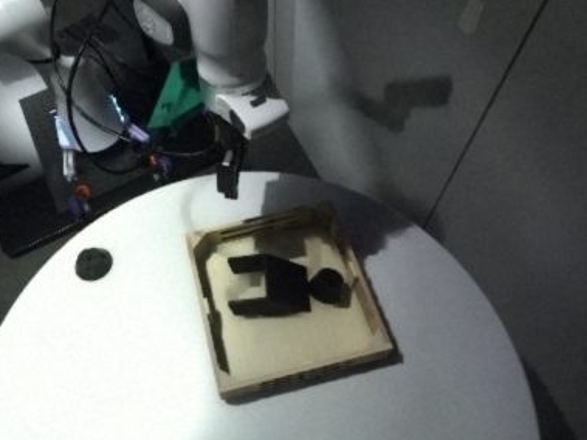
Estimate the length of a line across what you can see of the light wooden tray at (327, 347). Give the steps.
Physical size ≈ 30.5 cm
Edges: (266, 213), (307, 377)
Size in pixels = √((307 − 266)² + (377 − 213)²) = 169 px
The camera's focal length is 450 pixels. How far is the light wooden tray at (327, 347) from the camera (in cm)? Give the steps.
Depth = focal length × physical size ÷ size in pixels = 450 × 30.5 ÷ 169 = 81.2 cm
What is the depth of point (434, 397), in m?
0.710
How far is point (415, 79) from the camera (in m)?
1.261
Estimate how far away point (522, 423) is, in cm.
68.3
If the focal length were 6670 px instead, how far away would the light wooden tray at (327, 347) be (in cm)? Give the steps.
Depth = focal length × physical size ÷ size in pixels = 6670 × 30.5 ÷ 169 = 1203.8 cm
